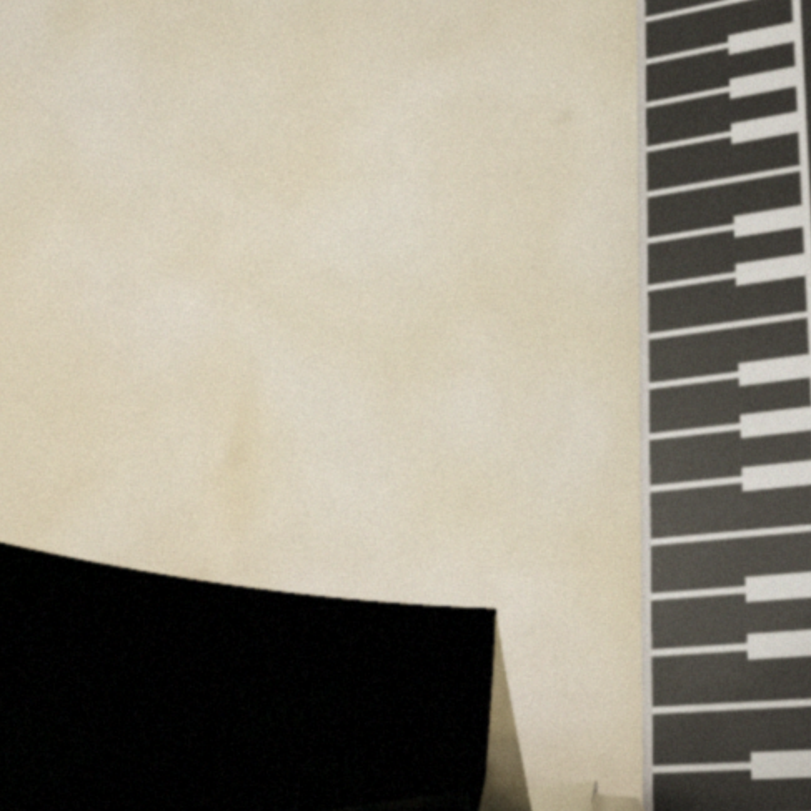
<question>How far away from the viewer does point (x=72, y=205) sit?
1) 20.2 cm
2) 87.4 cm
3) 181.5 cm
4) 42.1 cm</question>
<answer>1</answer>
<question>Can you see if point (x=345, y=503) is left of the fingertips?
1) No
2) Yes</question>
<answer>2</answer>
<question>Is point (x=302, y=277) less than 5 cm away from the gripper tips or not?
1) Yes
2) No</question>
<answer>2</answer>
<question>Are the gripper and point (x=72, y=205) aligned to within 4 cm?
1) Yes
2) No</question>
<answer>2</answer>
